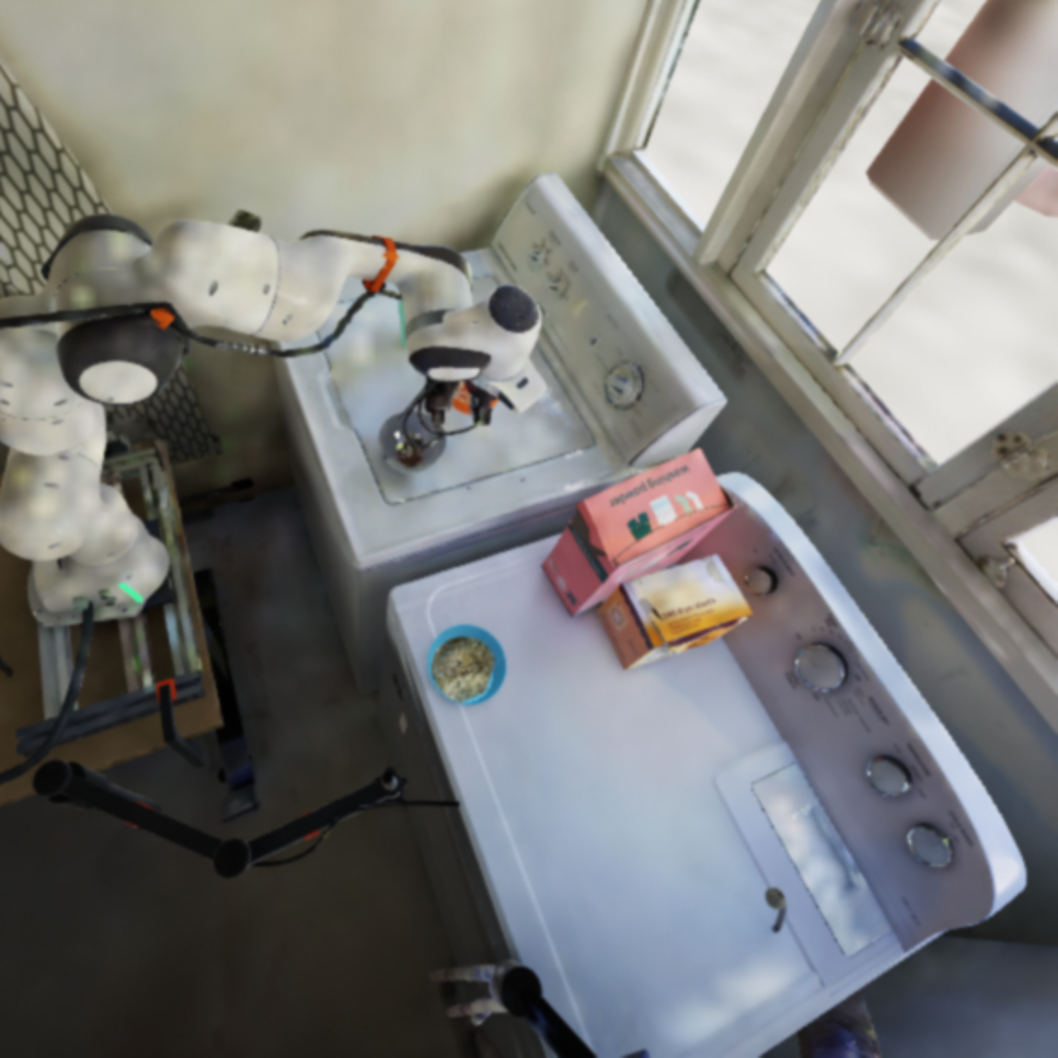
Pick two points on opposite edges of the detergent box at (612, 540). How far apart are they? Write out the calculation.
Physical size ~ 31.2 cm
Edge pixels: (546, 575), (719, 485)
Size in the image = sqrt((719 - 546)**2 + (575 - 485)**2) = 195 px
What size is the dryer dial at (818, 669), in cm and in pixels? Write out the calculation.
Physical size ~ 7.1 cm
Edge pixels: (805, 683), (838, 651)
Size in the image = sqrt((838 - 805)**2 + (683 - 651)**2) = 46 px
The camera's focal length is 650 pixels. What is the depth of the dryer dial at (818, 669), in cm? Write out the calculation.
Distance from the camera = focal length * physical size / size in the image = 650 * 7.1 / 46 = 100.3 cm
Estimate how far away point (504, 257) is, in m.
1.51
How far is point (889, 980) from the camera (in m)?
1.19
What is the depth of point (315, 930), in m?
1.55
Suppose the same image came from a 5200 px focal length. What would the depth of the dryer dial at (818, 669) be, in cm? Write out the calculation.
Distance from the camera = focal length * physical size / size in the image = 5200 * 7.1 / 46 = 802.6 cm
